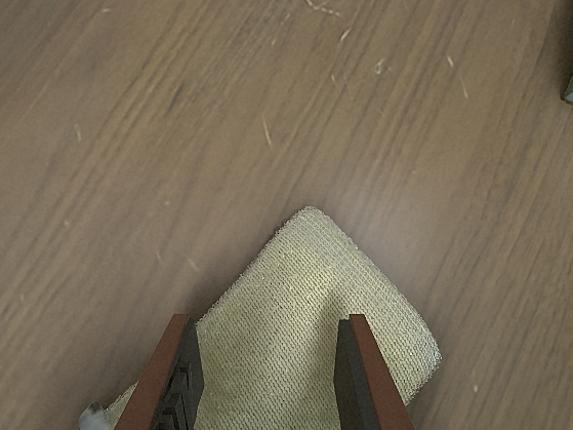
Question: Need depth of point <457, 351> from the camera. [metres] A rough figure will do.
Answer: 0.14 m

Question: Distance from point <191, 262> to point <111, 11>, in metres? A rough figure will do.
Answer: 0.13 m

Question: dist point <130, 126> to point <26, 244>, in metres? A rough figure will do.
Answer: 0.07 m

